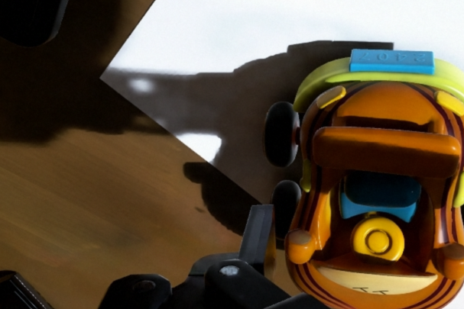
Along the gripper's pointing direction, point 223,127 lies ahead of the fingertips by 8.0 centimeters.
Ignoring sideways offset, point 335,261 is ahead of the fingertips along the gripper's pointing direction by 2.3 centimeters.
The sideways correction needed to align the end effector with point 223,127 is 7.2 centimeters to the left.
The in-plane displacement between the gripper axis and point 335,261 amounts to 1.9 centimeters to the left and 3.1 centimeters down.
